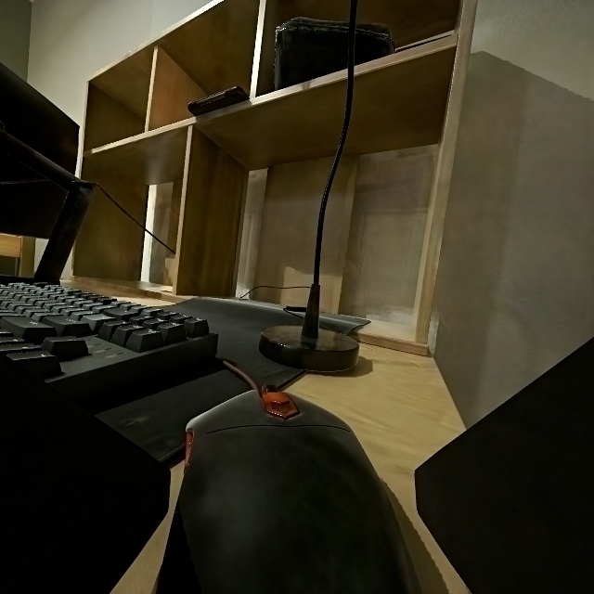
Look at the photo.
is it lined up with the spot at pixel x=406, y=389 within 4.7 cm or not no
To center the gripper's aim on the black lamp located at x=275, y=342, which vertical direction in the camera picture? up
Is the spot at pixel x=135, y=426 positioned less than 19 cm from the arm's fingertips? yes
What lateral offset separates the black lamp located at x=275, y=342 from the gripper's fingertips? 2.1 cm left
Q: lateral offset of the spot at pixel x=272, y=338 from the end effector's fingertips. 2.5 cm left
